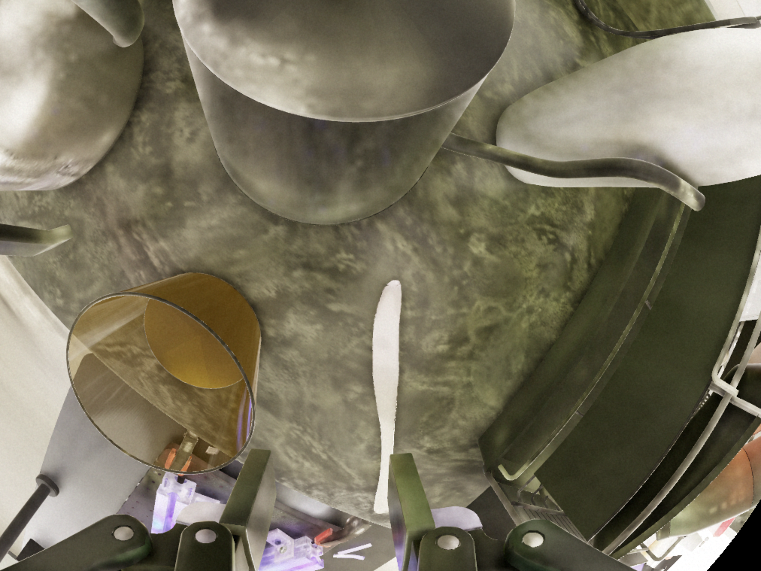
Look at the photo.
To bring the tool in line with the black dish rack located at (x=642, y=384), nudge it right.
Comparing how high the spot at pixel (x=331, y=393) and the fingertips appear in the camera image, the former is higher.
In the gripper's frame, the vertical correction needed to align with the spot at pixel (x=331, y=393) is 3cm down.
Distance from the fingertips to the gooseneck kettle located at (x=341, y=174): 10cm.
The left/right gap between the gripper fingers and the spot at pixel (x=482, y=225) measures 11cm right.
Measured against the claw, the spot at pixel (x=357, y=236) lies right.
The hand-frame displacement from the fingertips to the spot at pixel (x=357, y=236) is 1cm right, 8cm up and 13cm forward.
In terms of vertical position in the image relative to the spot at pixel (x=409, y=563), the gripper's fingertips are further up.
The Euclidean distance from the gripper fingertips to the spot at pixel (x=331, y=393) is 15cm.
